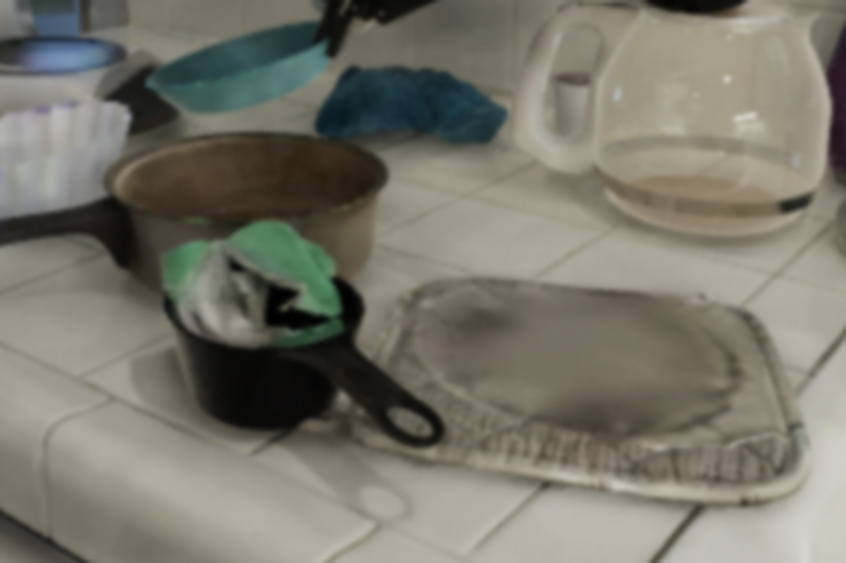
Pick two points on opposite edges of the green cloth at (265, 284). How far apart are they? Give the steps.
Actual span ≈ 8.0 cm
Endpoints: (162, 291), (332, 281)
Span in pixels = √((332 − 162)² + (291 − 281)²) = 170 px
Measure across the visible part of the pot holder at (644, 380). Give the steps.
Actual span ≈ 20.2 cm
Endpoints: (374, 349), (801, 415)
Span in pixels = √((801 − 374)² + (415 − 349)²) = 432 px
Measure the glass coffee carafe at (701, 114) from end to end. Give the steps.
Actual span ≈ 20.6 cm
Endpoints: (510, 111), (829, 117)
Span in pixels = √((829 − 510)² + (117 − 111)²) = 319 px
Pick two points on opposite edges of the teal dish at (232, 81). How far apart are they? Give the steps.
Actual span ≈ 11.6 cm
Endpoints: (164, 98), (326, 44)
Span in pixels = √((326 − 164)² + (98 − 44)²) = 171 px
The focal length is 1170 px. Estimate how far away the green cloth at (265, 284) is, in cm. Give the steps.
Distance from the camera = focal length × actual span / span in pixels = 1170 × 8.0 / 170 = 55.1 cm
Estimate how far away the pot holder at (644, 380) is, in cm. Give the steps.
Distance from the camera = focal length × actual span / span in pixels = 1170 × 20.2 / 432 = 54.7 cm
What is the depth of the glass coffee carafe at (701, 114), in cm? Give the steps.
Distance from the camera = focal length × actual span / span in pixels = 1170 × 20.6 / 319 = 75.6 cm
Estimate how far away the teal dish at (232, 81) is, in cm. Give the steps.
Distance from the camera = focal length × actual span / span in pixels = 1170 × 11.6 / 171 = 79.4 cm
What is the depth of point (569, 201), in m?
0.81
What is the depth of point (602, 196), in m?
0.82
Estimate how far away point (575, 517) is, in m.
0.46
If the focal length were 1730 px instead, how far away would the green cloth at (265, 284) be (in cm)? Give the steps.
Distance from the camera = focal length × actual span / span in pixels = 1730 × 8.0 / 170 = 81.4 cm
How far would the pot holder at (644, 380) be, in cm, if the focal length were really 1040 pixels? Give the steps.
Distance from the camera = focal length × actual span / span in pixels = 1040 × 20.2 / 432 = 48.6 cm
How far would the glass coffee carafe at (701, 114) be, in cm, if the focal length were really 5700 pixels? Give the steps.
Distance from the camera = focal length × actual span / span in pixels = 5700 × 20.6 / 319 = 368.1 cm
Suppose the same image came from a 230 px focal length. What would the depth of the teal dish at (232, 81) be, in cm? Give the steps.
Distance from the camera = focal length × actual span / span in pixels = 230 × 11.6 / 171 = 15.6 cm
